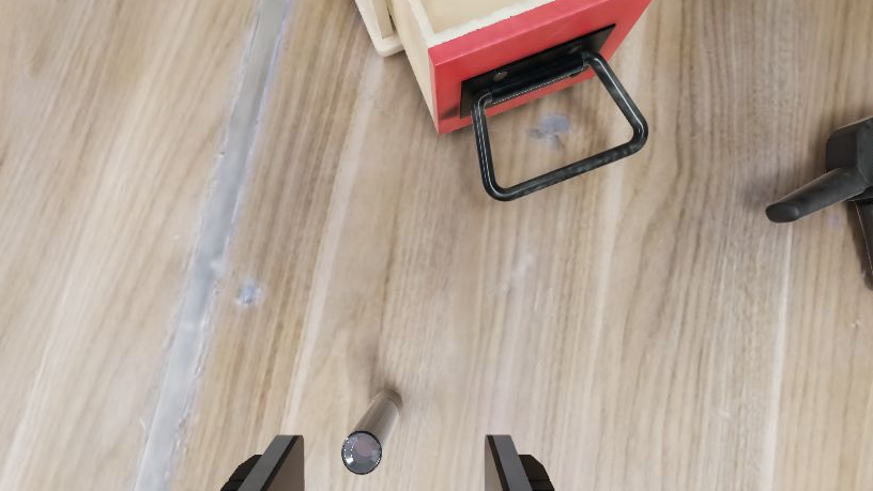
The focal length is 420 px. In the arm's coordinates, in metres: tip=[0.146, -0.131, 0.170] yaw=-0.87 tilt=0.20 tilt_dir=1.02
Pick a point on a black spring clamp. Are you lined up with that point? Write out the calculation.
Black spring clamp: pixel (871, 156)
Where the gripper would land: (426, 371)
Offset right in the picture: about 0.258 m
Offset up in the picture: about 0.126 m
Picture right, in the arm's axes = (cos(yaw), sin(yaw)) = (cos(-0.87), sin(-0.87)) = (0.645, -0.764)
Picture up, in the arm's axes = (-sin(yaw), cos(yaw)) = (0.764, 0.645)
Move = offset right * picture right + offset up * picture up = 0.258 * (0.645, -0.764) + 0.126 * (0.764, 0.645) = (0.263, -0.116) m
Goal = tip + move = (0.146, -0.131) + (0.263, -0.116) = (0.409, -0.247) m
Length of the move = sqrt(0.263^2 + (-0.116)^2) = 0.287 m
Lined up (within 0.02 m)? 0.287 >= 0.02, so no
